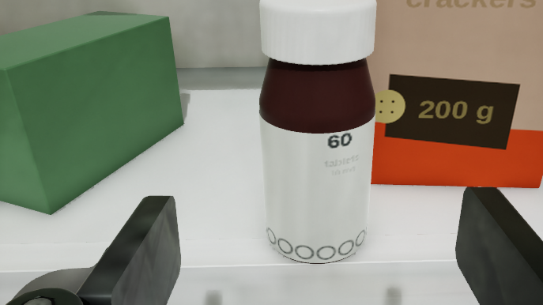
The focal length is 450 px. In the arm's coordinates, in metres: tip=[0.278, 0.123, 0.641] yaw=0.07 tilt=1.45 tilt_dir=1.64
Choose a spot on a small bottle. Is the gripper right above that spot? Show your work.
Small bottle: pixel (314, 155)
Going straight down, the gripper lands: below the picture
Gap right in the picture ≈ 0.001 m
Gap up in the picture ≈ 0.054 m
Picture right, in the arm's axes = (cos(yaw), sin(yaw)) = (cos(0.07), sin(0.07)) = (0.998, 0.070)
Picture up, in the arm's axes = (-sin(yaw), cos(yaw)) = (-0.070, 0.998)
Move = gap right × picture right + gap up × picture up = 0.001 × (0.998, 0.070) + 0.054 × (-0.070, 0.998) = (-0.003, 0.054) m
Goal = tip + move = (0.278, 0.123) + (-0.003, 0.054) = (0.275, 0.177) m
Length of the move = √((-0.003)² + 0.054²) = 0.054 m
Lined up (within 0.02 m)? 0.054 ≥ 0.02, so no
